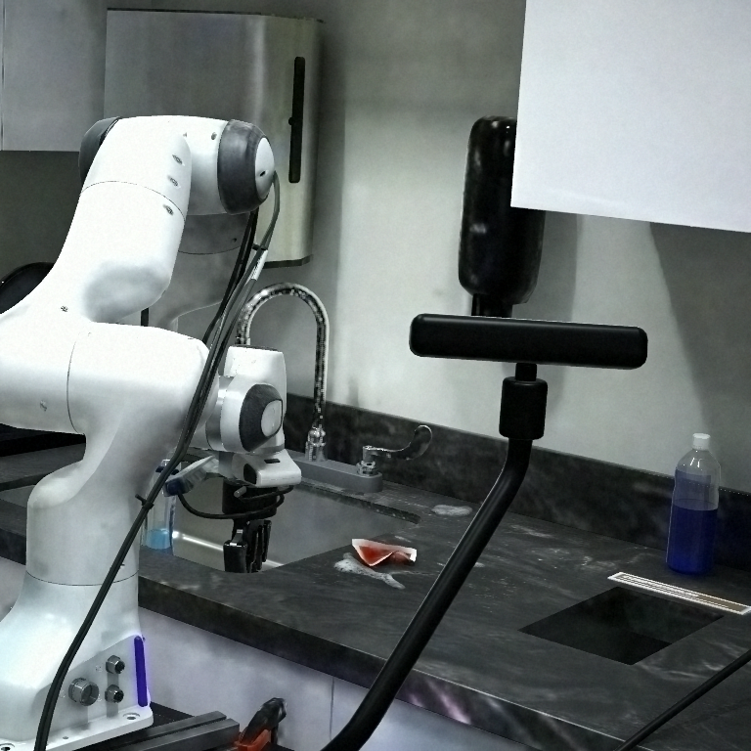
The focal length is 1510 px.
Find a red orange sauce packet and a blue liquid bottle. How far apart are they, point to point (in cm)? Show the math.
Red orange sauce packet: pixel (369, 556), depth ≈ 190.4 cm
Blue liquid bottle: pixel (695, 511), depth ≈ 191.5 cm
Difference across the image ≈ 41.8 cm
Depth difference = 191.5 - 190.4 = 1.1 cm
Distance = √(difference across the image² + depth difference²) = √(41.8² + 1.1²) = 41.8 cm
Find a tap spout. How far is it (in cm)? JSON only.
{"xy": [293, 288], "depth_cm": 225.1}
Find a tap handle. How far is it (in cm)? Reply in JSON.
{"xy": [418, 449], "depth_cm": 222.1}
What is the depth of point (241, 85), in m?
2.19
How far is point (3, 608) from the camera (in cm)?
198.5
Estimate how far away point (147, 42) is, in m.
2.30
